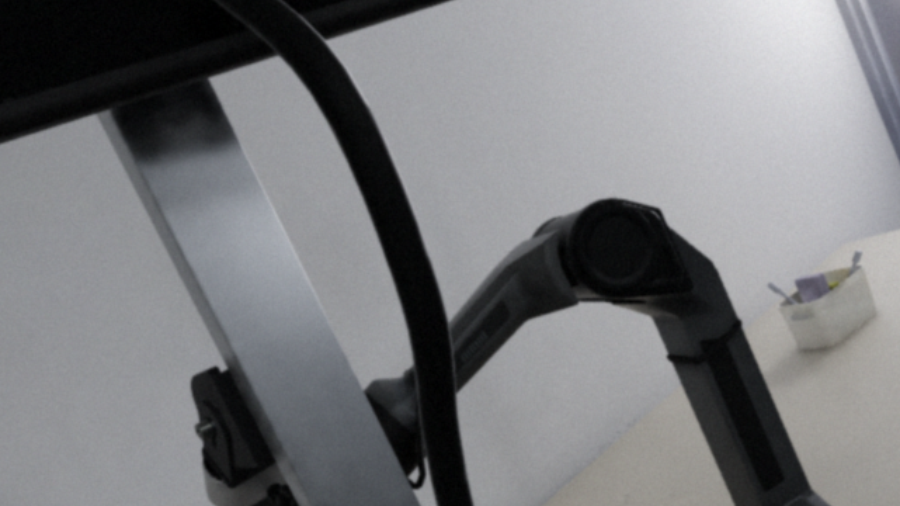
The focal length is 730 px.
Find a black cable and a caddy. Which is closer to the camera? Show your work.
Black cable: at (435, 384), depth: about 19.5 cm
Caddy: at (852, 295), depth: about 146.8 cm
Comparison: 19.5 < 146.8
Closer to the camera: black cable
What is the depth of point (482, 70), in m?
1.445
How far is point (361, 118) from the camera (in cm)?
17.5
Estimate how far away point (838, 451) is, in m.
1.037
